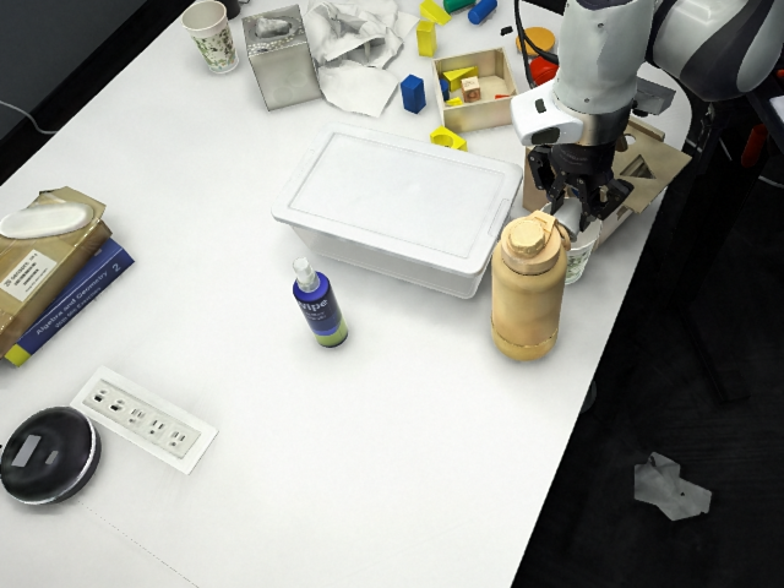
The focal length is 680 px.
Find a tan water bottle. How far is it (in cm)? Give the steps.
Position in the image: (521, 328)
Opposite edges: (492, 299), (561, 303)
Apparent span = sqrt((561 - 492)^2 + (303 - 299)^2) = 69 px
Real span ≈ 8.7 cm
Distance from the camera = focal length * real span / apparent span = 680 * 8.7 / 69 = 85.7 cm
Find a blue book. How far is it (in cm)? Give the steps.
Position in the image: (82, 294)
Opposite edges: (10, 361), (123, 248)
Apparent span = sqrt((123 - 10)^2 + (361 - 248)^2) = 160 px
Real span ≈ 24.0 cm
Distance from the camera = focal length * real span / apparent span = 680 * 24.0 / 160 = 102.0 cm
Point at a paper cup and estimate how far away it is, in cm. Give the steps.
Position in the image: (201, 22)
Opposite edges: (197, 46), (228, 26)
Apparent span = sqrt((228 - 197)^2 + (46 - 26)^2) = 37 px
Real span ≈ 7.2 cm
Distance from the camera = focal length * real span / apparent span = 680 * 7.2 / 37 = 132.3 cm
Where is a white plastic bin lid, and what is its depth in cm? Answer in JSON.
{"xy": [431, 188], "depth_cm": 99.5}
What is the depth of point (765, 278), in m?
1.75
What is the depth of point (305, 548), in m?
0.87
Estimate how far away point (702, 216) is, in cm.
138.9
